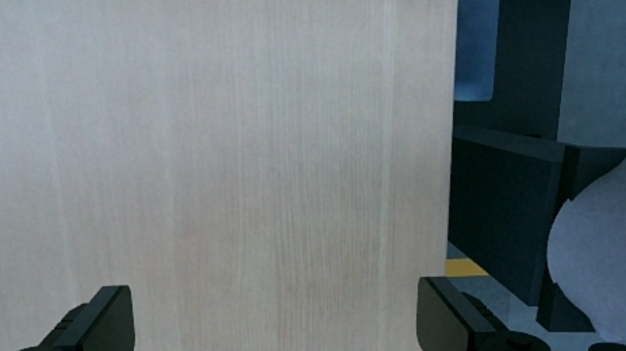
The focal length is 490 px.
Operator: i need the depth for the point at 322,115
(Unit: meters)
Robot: 0.421 meters.
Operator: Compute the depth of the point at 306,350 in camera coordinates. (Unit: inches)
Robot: 18.0 inches.
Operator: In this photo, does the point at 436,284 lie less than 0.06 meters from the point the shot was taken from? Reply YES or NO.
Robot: NO.
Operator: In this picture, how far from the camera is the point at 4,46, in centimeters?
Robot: 38.5 centimeters.
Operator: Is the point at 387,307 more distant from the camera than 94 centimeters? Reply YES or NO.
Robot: NO.
